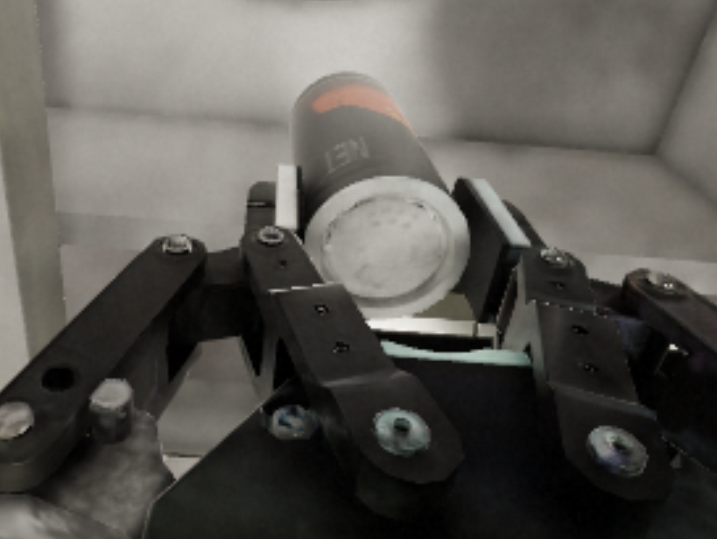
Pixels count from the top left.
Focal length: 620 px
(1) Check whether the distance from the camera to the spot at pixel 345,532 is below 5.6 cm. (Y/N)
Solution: N
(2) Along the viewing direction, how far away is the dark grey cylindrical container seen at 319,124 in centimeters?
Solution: 18.1
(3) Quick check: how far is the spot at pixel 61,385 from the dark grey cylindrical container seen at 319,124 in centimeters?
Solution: 11.7
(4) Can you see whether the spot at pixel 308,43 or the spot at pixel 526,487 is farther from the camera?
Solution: spot at pixel 308,43
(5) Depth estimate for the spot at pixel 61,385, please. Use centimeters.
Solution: 8.5
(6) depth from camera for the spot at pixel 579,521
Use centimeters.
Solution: 8.0
